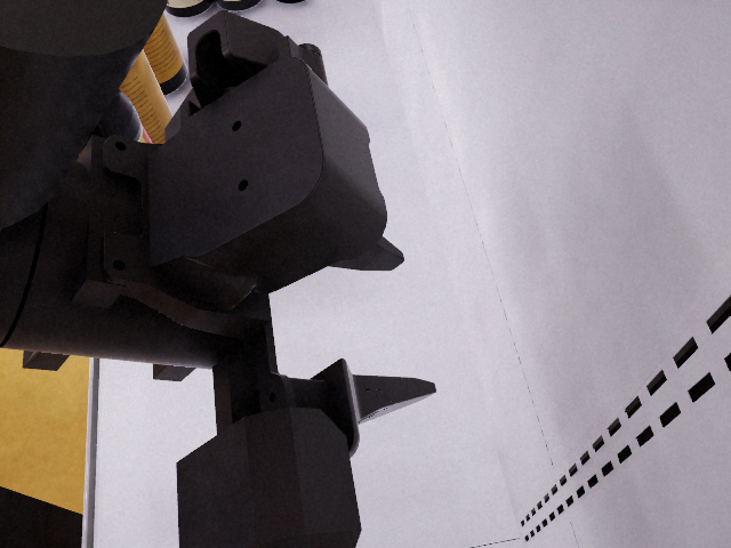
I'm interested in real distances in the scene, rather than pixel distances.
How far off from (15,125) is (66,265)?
6.7 cm

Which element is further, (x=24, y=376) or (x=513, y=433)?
(x=24, y=376)

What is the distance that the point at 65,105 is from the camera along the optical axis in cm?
10.5

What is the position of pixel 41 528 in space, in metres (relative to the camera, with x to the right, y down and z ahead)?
(-0.388, 0.304, 0.759)

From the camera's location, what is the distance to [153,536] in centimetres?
51.1

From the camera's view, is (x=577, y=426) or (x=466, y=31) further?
(x=466, y=31)

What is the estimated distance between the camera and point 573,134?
0.234 metres

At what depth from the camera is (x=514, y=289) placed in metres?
0.364

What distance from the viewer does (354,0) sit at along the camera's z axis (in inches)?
32.03

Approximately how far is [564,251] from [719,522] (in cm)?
11.9

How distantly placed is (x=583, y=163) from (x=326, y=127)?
11.6 cm

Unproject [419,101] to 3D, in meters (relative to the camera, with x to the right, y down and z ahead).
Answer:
(0.050, -0.159, 0.583)

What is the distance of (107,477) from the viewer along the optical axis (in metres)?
0.536

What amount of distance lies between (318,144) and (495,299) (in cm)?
29.2

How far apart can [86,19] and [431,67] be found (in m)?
0.425

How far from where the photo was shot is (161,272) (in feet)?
0.549

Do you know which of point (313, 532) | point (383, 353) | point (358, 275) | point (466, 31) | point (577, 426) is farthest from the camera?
point (358, 275)

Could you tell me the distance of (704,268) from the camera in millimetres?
164

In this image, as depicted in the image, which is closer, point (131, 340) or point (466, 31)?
point (131, 340)

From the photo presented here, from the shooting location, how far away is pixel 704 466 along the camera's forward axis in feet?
0.602

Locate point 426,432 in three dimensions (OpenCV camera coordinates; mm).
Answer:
(52, 134, 535)

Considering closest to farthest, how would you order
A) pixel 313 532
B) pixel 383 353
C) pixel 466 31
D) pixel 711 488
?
pixel 313 532
pixel 711 488
pixel 466 31
pixel 383 353

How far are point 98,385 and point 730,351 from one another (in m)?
0.557
